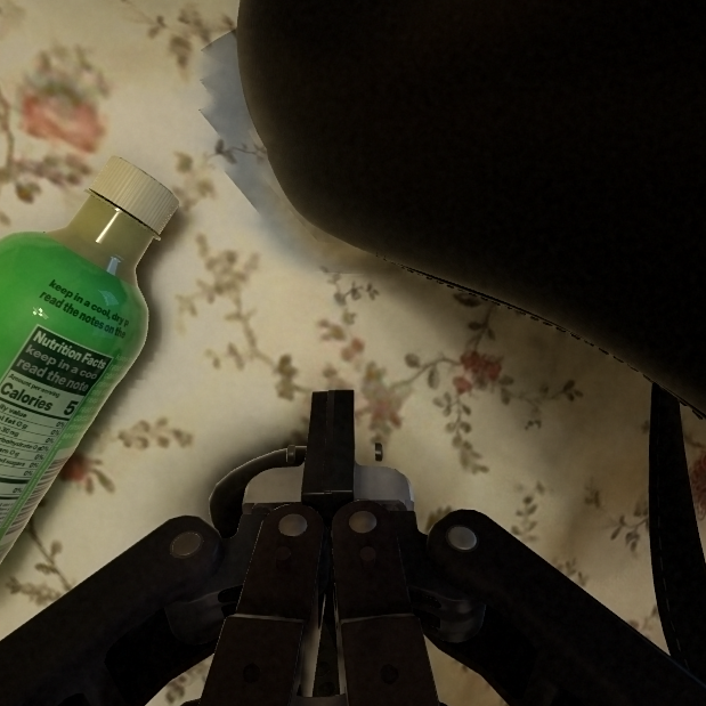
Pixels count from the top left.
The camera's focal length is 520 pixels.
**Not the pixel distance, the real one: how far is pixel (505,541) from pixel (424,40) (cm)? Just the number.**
9.7

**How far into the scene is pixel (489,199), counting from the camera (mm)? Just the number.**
101

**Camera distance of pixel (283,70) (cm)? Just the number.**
15.2

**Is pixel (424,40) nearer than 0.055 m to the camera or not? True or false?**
False

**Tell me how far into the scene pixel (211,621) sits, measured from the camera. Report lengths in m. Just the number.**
0.095

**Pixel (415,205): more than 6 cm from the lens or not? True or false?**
True

